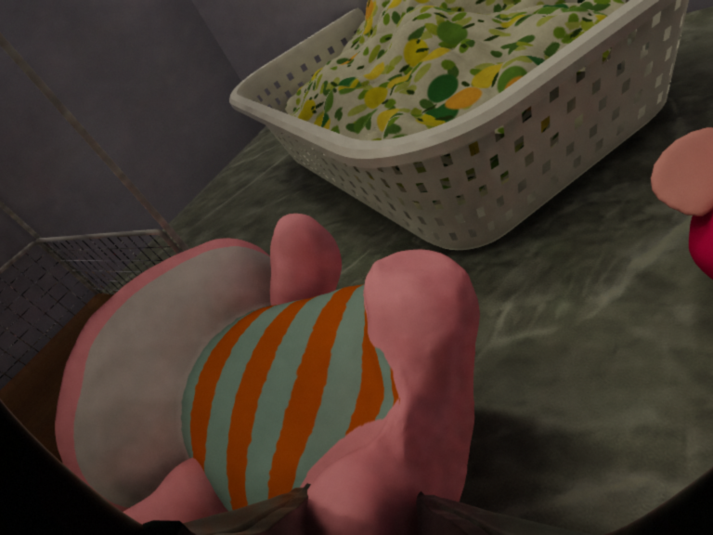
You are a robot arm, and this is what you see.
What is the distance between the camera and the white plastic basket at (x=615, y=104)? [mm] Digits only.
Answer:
237
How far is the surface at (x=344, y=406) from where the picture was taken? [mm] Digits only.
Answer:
118
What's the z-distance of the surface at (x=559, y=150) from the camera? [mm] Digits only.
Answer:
232
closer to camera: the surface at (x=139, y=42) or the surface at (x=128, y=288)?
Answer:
surface at (x=128, y=288)
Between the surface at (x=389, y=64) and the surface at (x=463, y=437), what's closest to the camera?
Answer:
surface at (x=463, y=437)
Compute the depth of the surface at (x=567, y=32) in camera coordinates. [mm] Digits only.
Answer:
258
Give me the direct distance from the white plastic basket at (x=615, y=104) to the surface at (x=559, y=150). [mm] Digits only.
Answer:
42
